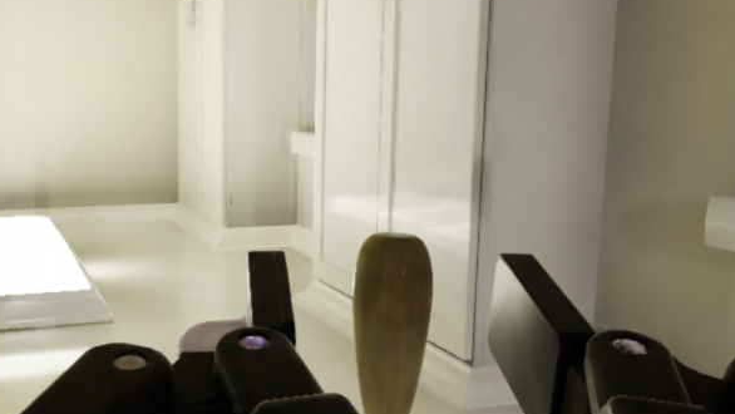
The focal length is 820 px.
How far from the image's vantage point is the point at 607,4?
179.2 cm

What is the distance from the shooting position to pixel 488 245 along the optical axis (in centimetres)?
174.9

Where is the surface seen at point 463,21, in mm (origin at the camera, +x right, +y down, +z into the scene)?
(188, -378, 1733)

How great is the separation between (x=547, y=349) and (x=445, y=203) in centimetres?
168.3

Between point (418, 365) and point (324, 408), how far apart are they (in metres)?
0.080

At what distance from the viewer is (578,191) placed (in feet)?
6.002

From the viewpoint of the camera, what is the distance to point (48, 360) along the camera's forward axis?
1873mm

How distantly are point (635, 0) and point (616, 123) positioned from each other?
0.817ft

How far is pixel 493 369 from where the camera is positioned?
1.786 meters

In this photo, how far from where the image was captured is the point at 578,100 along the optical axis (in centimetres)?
179.6

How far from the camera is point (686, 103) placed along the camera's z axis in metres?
1.656

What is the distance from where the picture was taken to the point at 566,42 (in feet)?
5.777

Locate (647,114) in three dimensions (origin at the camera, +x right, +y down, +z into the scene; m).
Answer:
(0.546, -0.183, 1.741)

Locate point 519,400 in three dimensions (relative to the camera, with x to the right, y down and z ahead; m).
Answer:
(0.027, 0.036, 0.157)

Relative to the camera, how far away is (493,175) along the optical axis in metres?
1.730

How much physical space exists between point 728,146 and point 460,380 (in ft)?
2.217

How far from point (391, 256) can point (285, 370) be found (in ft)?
0.201
